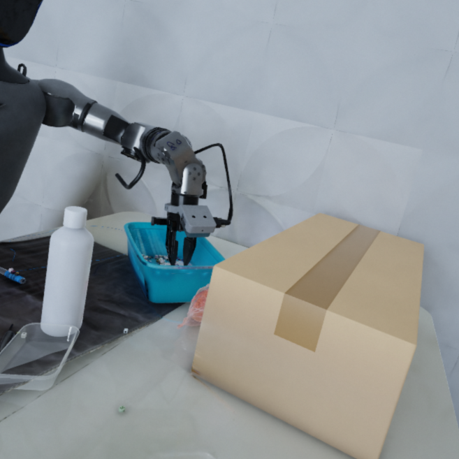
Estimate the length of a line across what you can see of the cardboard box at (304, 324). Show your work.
Real span ≈ 23.0 cm
Endpoints: (207, 292), (412, 360)
Span in the image = sqrt((412 - 207)^2 + (360 - 292)^2) = 216 px
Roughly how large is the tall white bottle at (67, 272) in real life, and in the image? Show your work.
Real span ≈ 12.3 cm
Endpoints: (60, 324), (73, 228)
Span in the image = sqrt((73 - 60)^2 + (324 - 228)^2) = 97 px
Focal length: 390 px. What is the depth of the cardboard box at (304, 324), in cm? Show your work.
Depth = focal length * real span / span in the image = 390 * 23.0 / 216 = 41.5 cm
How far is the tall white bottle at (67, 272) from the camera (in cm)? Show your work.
Depth = focal length * real span / span in the image = 390 * 12.3 / 97 = 49.5 cm
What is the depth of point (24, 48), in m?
1.132
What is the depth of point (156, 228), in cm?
79.0
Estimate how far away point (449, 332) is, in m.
0.884
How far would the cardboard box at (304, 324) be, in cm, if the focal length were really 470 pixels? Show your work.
Depth = focal length * real span / span in the image = 470 * 23.0 / 216 = 50.0 cm
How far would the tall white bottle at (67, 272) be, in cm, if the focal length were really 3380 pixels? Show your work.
Depth = focal length * real span / span in the image = 3380 * 12.3 / 97 = 428.6 cm
